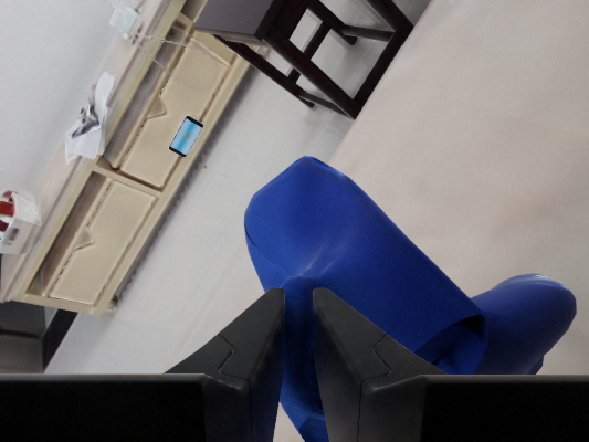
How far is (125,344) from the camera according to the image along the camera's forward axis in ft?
5.515

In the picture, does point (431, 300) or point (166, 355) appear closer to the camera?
point (431, 300)

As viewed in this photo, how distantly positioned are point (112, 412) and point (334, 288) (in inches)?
3.60

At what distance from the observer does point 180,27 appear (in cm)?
147.8

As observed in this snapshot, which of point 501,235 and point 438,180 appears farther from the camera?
point 438,180

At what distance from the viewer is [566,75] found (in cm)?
35.3

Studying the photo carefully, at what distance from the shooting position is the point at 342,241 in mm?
149

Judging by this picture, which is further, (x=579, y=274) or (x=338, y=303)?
(x=579, y=274)

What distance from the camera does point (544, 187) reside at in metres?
0.335

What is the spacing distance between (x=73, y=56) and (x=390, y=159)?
169.2cm

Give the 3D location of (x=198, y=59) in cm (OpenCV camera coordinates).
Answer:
(-36.7, -61.7, 156.9)

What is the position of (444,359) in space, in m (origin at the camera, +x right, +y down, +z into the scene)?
(0.041, 0.038, 0.113)

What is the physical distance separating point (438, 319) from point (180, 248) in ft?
5.237

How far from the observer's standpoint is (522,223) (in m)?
0.337

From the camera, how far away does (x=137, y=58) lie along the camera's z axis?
1418 millimetres

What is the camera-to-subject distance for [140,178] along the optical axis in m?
1.661

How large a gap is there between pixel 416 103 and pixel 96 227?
1526 millimetres
